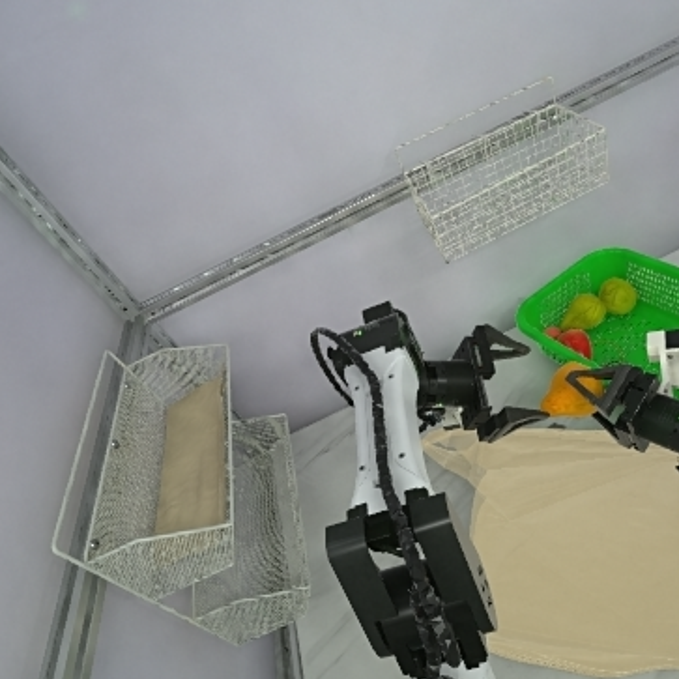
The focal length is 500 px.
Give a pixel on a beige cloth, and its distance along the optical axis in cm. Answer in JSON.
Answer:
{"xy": [189, 462], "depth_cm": 67.5}

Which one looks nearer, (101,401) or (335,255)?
(101,401)

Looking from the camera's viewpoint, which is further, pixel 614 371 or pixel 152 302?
pixel 152 302

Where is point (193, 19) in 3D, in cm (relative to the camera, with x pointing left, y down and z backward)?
(17.0, -38.7, -70.8)

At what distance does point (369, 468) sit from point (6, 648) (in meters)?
0.337

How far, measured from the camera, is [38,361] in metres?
0.643

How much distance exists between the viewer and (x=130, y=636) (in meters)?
0.538

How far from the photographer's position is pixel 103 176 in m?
0.792

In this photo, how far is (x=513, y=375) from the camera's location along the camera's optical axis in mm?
942

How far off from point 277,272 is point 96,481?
1.480ft

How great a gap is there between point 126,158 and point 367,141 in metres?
0.348

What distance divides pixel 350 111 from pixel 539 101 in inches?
12.12

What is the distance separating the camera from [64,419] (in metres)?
0.630

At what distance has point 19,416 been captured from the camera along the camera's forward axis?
57.0 centimetres

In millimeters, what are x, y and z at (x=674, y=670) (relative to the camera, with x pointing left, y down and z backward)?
(-400, 397, -506)

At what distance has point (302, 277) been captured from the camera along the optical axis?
92.7cm

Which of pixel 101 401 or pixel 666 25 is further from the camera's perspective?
pixel 666 25

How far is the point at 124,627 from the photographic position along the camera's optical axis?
53.8 centimetres
